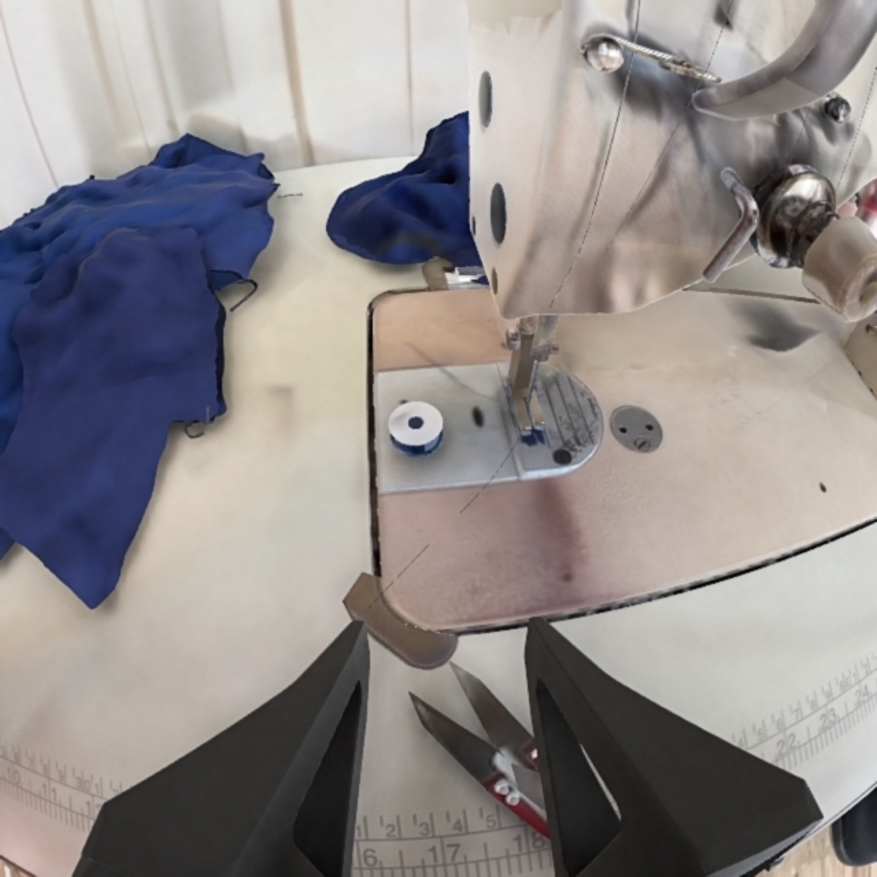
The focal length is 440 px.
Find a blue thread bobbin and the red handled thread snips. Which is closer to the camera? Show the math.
Blue thread bobbin: at (414, 422), depth ≈ 17.5 cm
Red handled thread snips: at (474, 747), depth ≈ 10.8 cm
Compare the depths: 10.8 < 17.5
Closer: red handled thread snips
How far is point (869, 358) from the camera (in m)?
0.195
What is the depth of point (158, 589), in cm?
13.7
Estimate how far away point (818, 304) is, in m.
0.254
